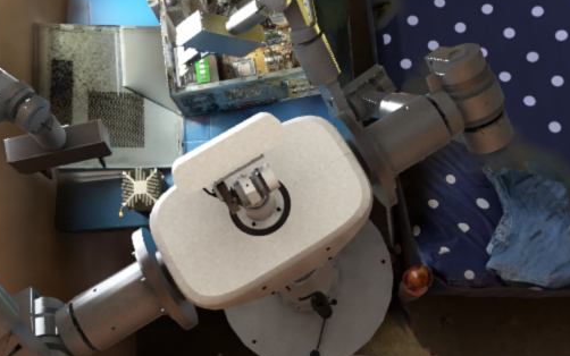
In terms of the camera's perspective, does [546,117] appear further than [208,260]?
Yes

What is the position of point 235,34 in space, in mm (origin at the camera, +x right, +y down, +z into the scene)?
(-102, -297, 1469)

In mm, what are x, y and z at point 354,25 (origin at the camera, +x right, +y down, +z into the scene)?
(257, -563, 2592)

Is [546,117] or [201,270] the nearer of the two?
[201,270]

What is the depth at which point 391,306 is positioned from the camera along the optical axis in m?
2.354

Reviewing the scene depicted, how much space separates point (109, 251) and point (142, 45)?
2.266 ft

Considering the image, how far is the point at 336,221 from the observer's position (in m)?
1.052

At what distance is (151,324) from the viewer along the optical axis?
7.918 ft

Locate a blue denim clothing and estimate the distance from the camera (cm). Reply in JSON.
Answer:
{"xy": [522, 246], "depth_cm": 178.9}

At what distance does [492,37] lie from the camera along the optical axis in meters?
2.041

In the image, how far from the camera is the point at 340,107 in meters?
1.503

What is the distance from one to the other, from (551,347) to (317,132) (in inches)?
61.39

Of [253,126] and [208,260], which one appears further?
[208,260]

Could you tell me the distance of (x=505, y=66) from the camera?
2007 millimetres

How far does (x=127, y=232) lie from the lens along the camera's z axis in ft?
7.916

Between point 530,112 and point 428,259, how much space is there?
1.651 feet

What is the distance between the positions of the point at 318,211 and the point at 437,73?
1.023ft

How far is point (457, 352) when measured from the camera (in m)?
2.303
